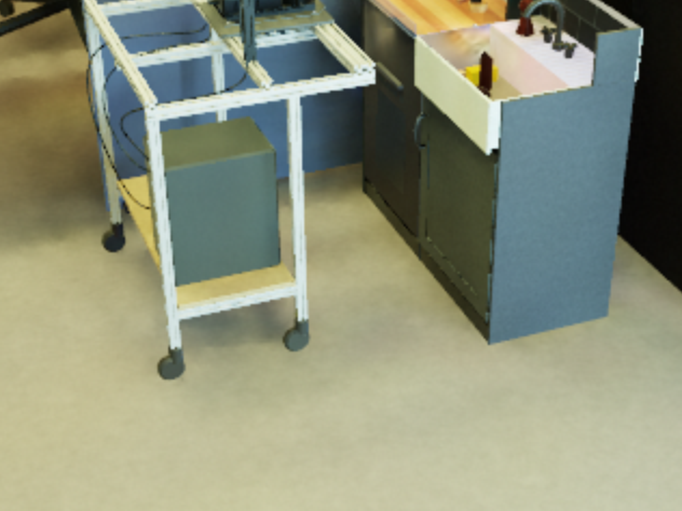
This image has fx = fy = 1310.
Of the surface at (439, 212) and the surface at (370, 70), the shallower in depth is the surface at (370, 70).
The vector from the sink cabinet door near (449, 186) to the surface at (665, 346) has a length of 54 cm.
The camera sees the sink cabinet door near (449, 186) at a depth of 268 cm.
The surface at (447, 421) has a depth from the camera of 245 cm.
